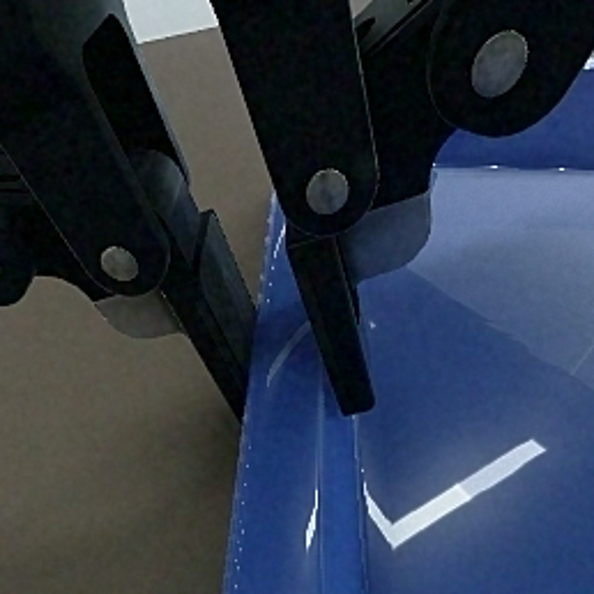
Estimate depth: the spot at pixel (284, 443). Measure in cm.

6.7 cm

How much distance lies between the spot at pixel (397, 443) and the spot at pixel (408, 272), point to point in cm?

6.9 cm

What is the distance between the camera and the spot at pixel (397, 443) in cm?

10.6 cm

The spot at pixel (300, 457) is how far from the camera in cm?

6.6 cm

